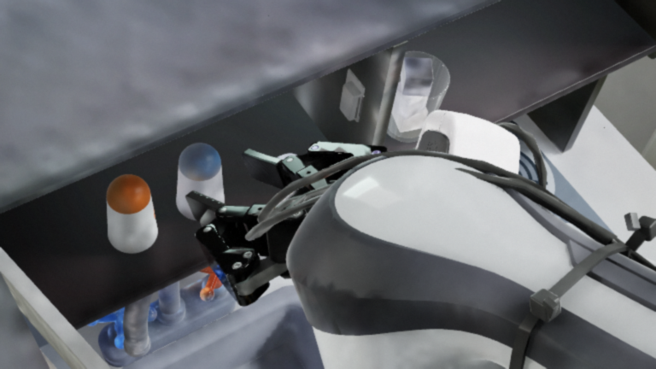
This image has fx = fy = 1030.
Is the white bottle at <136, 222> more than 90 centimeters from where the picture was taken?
no
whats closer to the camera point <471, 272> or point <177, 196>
point <471, 272>
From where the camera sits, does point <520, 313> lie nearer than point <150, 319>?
yes
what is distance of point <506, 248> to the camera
about 36.6 centimeters
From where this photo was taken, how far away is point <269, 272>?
about 60.6 centimeters
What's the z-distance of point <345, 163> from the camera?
about 43.8 centimeters
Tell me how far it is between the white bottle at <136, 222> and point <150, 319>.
about 18.7 centimeters
